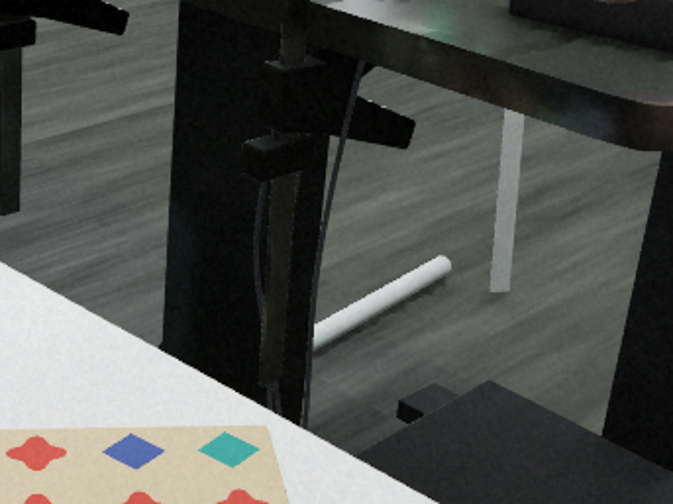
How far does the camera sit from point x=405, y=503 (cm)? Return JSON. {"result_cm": 37.0}
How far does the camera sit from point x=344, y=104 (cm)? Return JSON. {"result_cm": 75.8}
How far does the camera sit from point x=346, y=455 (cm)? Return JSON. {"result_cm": 38.6}
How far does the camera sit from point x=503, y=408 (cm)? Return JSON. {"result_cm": 164.2}
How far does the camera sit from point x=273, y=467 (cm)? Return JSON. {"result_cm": 27.8}
